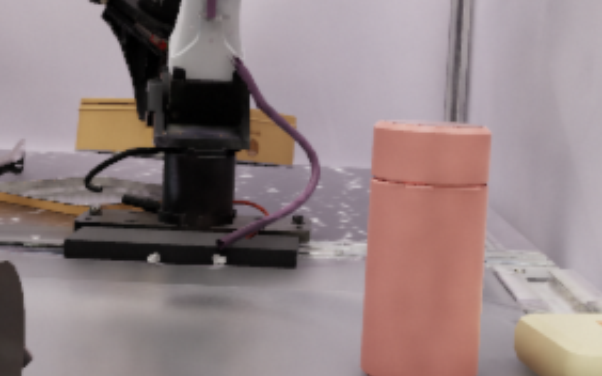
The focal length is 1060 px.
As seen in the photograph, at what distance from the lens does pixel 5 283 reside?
10.34 inches

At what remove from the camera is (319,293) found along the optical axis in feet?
2.50

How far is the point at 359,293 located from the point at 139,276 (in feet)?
0.53

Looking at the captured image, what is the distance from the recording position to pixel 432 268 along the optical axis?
20.83 inches

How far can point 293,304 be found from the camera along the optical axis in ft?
2.37

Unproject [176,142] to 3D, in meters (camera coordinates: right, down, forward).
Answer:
(-0.106, -0.040, 0.918)

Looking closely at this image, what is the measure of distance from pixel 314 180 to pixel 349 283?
182 millimetres

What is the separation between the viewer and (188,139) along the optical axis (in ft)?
3.02

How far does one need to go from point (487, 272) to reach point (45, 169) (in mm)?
779

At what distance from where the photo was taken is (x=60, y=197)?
1.21 metres

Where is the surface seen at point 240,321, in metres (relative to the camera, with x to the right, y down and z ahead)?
(-0.037, 0.082, 0.670)

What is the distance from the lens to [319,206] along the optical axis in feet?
4.07

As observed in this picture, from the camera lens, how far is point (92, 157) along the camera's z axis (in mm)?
1663

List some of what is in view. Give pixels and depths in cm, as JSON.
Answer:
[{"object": "pale yellow box", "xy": [590, 349], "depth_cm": 52.2}, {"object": "pink flask", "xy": [440, 287], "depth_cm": 53.1}]
